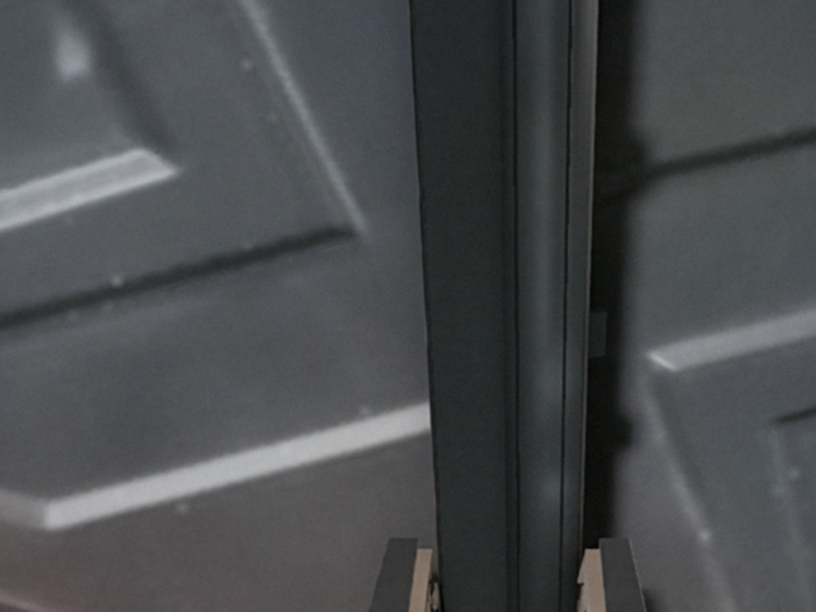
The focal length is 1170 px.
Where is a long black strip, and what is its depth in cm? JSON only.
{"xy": [494, 49], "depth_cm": 12.2}
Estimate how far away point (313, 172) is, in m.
0.155
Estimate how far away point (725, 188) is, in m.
0.172
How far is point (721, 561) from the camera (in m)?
0.205
